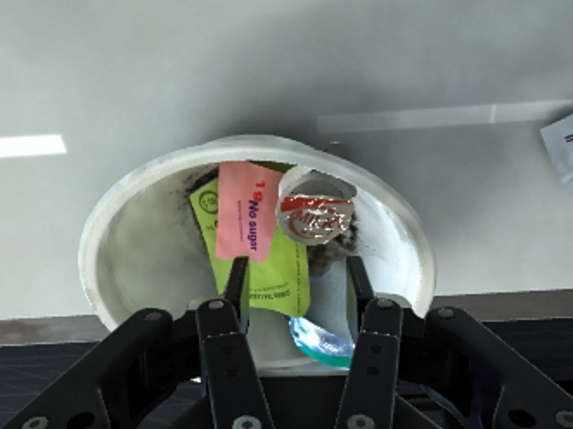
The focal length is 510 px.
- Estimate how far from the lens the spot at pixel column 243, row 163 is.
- 23.4 cm.
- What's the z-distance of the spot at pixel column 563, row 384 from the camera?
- 54.8 cm.
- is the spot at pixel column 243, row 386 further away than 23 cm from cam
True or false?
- False.
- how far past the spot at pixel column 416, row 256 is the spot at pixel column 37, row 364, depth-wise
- 163.0 cm.
